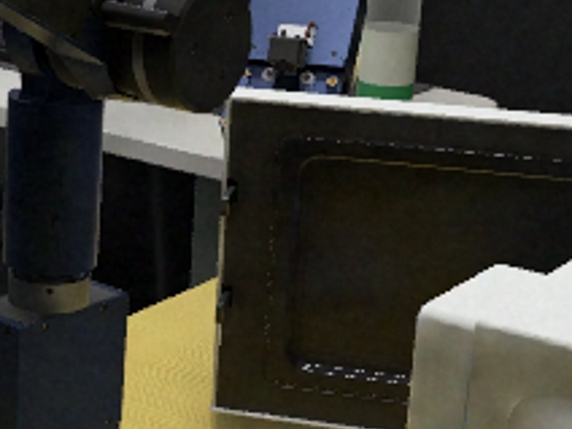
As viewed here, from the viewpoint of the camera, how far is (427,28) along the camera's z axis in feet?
7.207

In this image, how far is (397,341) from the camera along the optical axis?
116.1 cm

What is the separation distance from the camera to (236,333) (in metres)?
1.174

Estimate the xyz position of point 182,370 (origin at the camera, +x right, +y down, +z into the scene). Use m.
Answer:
(-0.081, 0.123, 1.295)

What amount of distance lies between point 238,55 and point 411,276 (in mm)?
411

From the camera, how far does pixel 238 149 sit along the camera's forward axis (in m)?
1.134

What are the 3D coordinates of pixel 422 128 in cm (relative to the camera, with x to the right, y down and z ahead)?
(8.9, -5.6, 110.7)

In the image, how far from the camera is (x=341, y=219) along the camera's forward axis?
1.144 m

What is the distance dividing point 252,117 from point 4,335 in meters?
0.366

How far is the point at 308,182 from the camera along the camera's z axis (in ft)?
3.739

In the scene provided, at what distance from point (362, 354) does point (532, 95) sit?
3.337 feet

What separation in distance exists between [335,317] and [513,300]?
41.1 centimetres

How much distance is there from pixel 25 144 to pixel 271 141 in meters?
0.356

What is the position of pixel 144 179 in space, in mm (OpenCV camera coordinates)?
(-225, -57, 2616)

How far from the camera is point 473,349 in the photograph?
0.739 metres

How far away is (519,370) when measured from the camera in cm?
73.0

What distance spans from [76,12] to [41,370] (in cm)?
19.6

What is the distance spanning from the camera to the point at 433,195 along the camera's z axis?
112.7 centimetres
